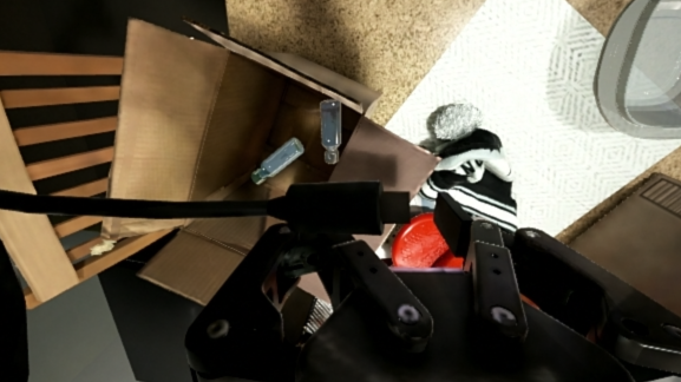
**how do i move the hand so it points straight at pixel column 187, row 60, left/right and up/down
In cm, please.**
Left: 17.5 centimeters, then up: 8.8 centimeters.

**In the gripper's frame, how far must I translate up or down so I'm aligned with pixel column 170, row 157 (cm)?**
Down: 1.3 centimeters.

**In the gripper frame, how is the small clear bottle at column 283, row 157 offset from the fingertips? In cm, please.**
Left: 13.1 centimeters, then down: 6.6 centimeters, then forward: 30.1 centimeters.

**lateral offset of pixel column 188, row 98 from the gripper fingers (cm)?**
Left: 18.6 centimeters.

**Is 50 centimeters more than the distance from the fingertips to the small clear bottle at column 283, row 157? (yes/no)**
Yes.

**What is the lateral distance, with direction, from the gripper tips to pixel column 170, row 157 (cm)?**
Left: 22.1 centimeters.

